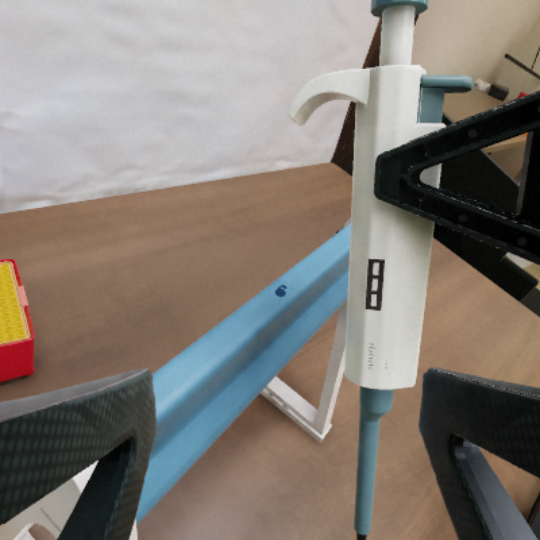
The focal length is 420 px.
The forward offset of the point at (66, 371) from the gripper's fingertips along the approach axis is 35 cm.
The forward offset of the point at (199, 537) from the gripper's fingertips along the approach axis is 24 cm.
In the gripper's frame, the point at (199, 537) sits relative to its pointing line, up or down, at 29 cm down.
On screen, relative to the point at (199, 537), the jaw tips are higher.
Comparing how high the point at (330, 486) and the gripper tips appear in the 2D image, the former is lower.
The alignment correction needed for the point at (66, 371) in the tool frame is 23 cm to the left and 17 cm down.
